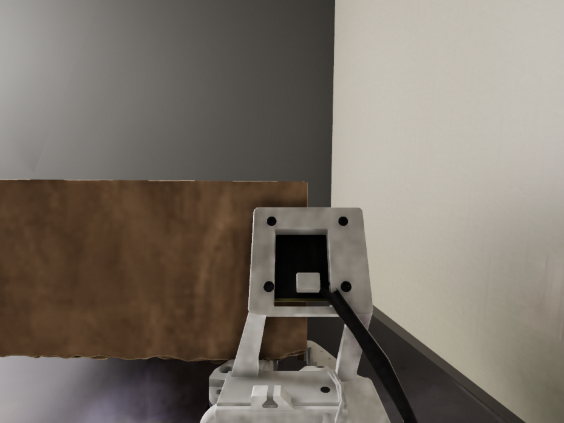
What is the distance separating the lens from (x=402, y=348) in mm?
277

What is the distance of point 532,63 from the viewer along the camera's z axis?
1087 mm

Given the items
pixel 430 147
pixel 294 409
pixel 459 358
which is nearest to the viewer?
pixel 294 409

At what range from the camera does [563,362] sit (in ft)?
3.274

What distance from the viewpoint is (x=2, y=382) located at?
9.45 inches

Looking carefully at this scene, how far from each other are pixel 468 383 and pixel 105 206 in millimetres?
1658

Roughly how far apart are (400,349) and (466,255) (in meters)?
1.312

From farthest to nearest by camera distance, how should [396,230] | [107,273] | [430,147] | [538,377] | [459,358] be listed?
[396,230] > [430,147] > [459,358] > [538,377] > [107,273]

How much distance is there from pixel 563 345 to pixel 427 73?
129.1cm

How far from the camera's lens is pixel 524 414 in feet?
3.691

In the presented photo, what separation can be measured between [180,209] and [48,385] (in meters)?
0.192

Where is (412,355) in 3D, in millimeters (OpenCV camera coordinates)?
(111, 123, 267)

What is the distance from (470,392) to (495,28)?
1478mm

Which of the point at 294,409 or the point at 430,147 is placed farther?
the point at 430,147

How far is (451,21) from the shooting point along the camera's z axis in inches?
56.85

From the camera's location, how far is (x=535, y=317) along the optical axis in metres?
1.085

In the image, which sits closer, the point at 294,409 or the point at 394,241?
the point at 294,409

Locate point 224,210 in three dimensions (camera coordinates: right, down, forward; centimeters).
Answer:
(-2.8, 0.0, 15.7)

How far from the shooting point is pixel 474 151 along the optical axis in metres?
1.329

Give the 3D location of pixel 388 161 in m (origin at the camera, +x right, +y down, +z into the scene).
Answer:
(0.659, -0.305, 1.959)

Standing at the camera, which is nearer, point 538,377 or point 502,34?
point 538,377

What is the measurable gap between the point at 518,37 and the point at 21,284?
5.013ft

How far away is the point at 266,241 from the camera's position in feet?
0.424
